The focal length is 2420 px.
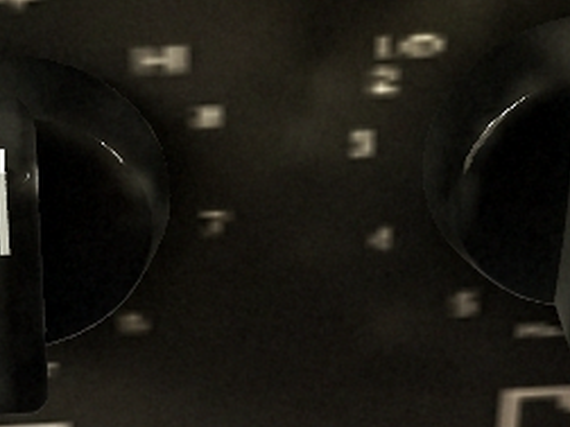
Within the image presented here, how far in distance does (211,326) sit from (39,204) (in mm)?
42

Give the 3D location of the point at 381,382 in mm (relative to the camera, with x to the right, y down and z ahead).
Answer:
(14, 25, 356)

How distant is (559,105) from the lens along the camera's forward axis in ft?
1.04

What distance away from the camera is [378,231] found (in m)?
0.34

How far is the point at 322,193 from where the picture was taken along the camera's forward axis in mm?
335

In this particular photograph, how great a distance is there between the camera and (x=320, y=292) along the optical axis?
34.5 cm

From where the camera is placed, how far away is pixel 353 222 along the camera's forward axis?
0.34m

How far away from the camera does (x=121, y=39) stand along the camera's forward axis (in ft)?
1.04

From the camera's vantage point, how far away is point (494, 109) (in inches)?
12.55

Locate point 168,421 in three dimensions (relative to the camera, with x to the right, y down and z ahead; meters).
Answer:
(-0.017, 0.031, 0.356)

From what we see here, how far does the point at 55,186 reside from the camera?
315 millimetres

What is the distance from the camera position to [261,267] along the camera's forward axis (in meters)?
0.34

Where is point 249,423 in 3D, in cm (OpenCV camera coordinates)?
(-0.5, 3.1, 35.8)

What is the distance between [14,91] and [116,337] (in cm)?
5.0
